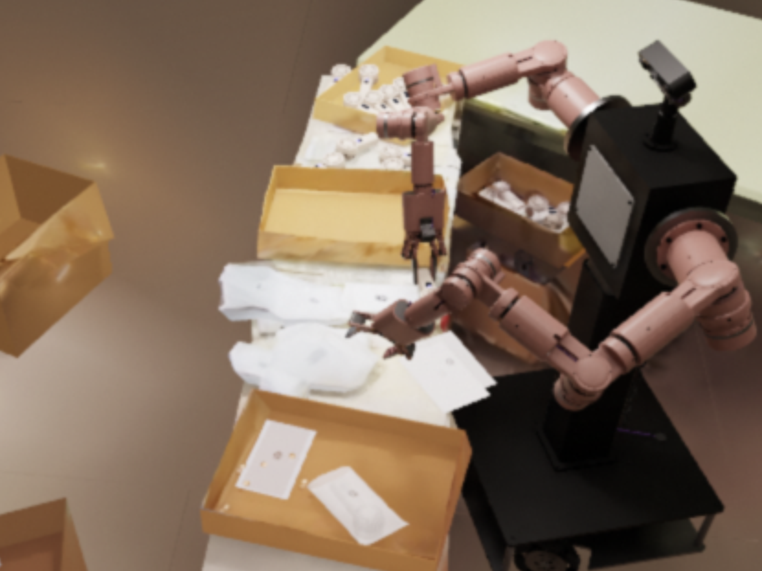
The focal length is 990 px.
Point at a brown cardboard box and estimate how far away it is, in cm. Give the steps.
Position in the image: (386, 463)
Endpoints: (222, 457), (455, 507)
Span in the image = sqrt((455 - 222)^2 + (507 - 457)^2) = 238 px
Real span ≈ 45.4 cm
Depth = focal length * real span / span in the image = 990 * 45.4 / 238 = 188.8 cm
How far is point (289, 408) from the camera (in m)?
2.046
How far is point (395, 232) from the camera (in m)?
2.489
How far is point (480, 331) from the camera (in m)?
3.231
